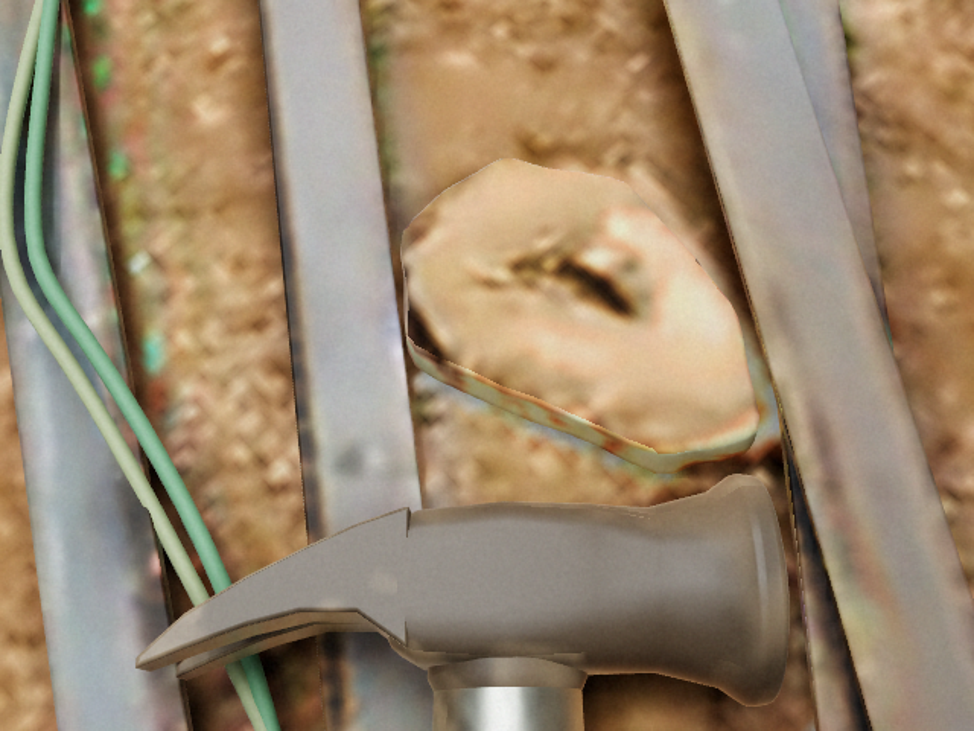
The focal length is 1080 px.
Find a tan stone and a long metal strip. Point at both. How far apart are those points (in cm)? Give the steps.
Tan stone: at (594, 337), depth ≈ 17.2 cm
Long metal strip: at (783, 250), depth ≈ 17.2 cm
Difference in the image plane ≈ 3.3 cm
Depth difference = 17.2 − 17.2 = 0.0 cm
Distance = √(difference in the image plane² + depth difference²) = √(3.3² + 0.0²) = 3.3 cm
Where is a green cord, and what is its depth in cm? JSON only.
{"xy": [40, 37], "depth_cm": 19.2}
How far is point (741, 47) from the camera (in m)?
0.184
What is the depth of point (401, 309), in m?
0.186
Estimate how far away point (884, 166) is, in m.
0.190
